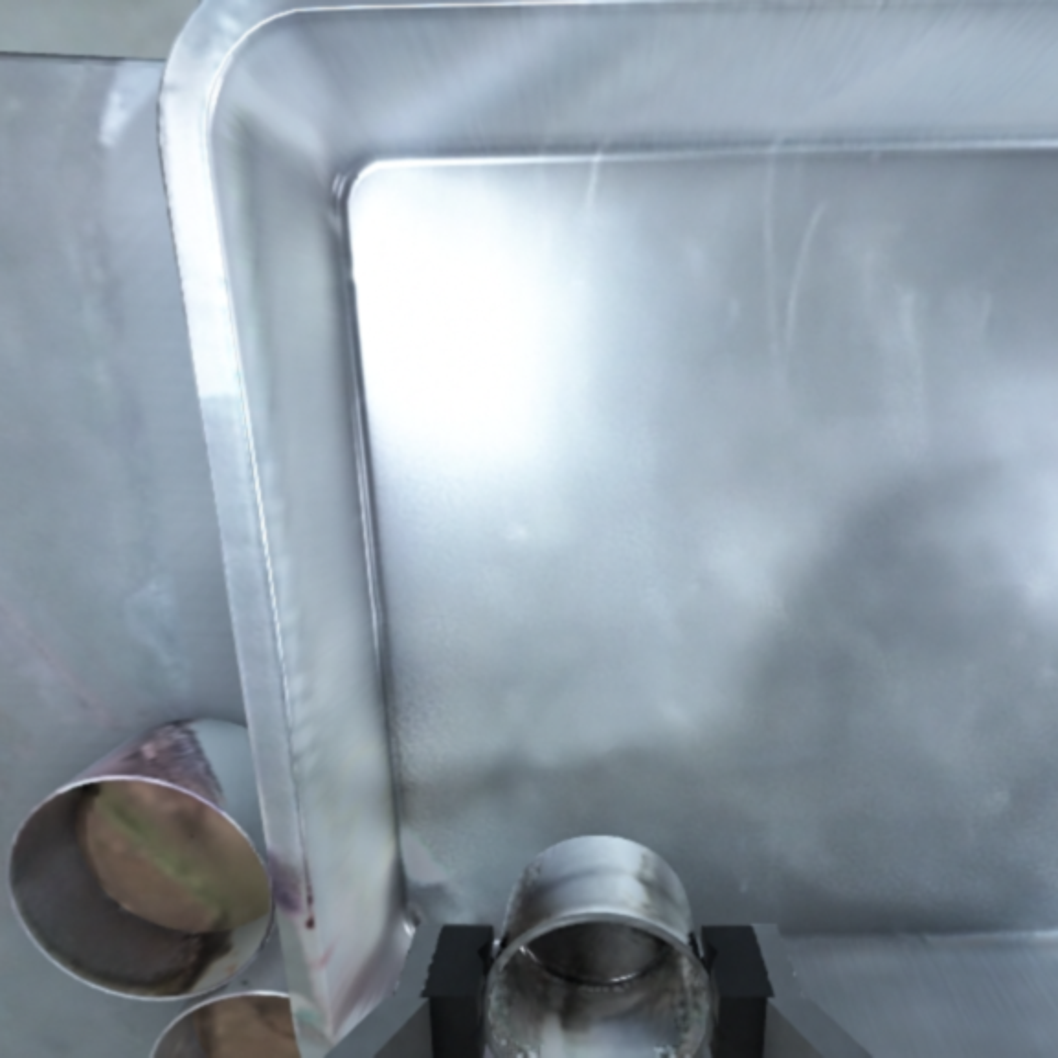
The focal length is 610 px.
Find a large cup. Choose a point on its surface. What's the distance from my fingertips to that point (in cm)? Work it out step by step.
Where the fingertips would meet: pixel (597, 943), depth ≈ 12.6 cm
Large cup: pixel (179, 862), depth ≈ 17.2 cm
Forward = object depth − fingertip depth = 17.2 − 12.6 = 4.6 cm
Right of the fingertips ≈ -11.7 cm
Down from the fingertips ≈ 0.8 cm
Distance = √(forward² + right² + down²) = √(4.6² + (-11.7)² + 0.8²) = 12.6 cm
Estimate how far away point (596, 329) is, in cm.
15.1
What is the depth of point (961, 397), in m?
0.156
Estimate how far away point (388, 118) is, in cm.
13.0
